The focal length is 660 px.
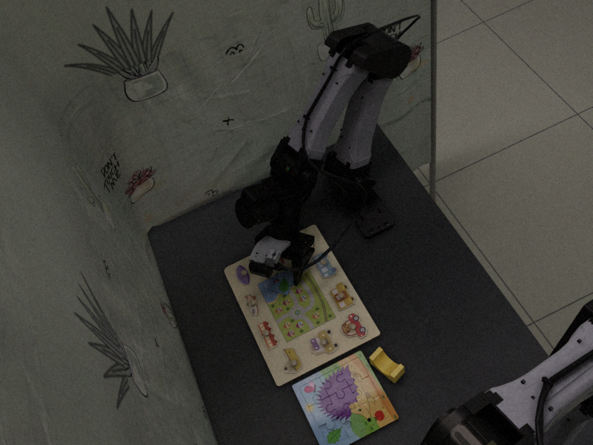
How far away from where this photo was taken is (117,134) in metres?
1.228

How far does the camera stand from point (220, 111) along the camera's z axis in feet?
4.264

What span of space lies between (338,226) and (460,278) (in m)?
0.273

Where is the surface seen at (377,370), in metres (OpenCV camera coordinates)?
(0.148, 0.269, 1.200)

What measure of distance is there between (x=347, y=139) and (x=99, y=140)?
0.456 metres

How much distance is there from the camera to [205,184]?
1.431 meters

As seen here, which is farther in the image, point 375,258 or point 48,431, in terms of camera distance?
point 375,258

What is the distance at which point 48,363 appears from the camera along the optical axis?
58.7 centimetres

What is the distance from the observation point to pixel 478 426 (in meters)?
0.596

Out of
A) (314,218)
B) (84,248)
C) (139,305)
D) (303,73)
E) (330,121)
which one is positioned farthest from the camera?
(314,218)

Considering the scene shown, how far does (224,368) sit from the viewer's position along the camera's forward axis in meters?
1.254

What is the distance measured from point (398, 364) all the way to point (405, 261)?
0.705ft

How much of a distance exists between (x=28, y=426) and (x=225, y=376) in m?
0.760

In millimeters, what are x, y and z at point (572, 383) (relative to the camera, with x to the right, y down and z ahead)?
(270, 157, 645)

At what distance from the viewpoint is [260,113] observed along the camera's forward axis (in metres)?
1.348

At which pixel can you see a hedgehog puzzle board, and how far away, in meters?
[342, 434], 1.144 meters

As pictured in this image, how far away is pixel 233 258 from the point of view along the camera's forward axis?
1387mm

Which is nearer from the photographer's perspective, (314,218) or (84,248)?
(84,248)

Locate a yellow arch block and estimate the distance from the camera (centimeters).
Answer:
[395, 375], 116.1 centimeters
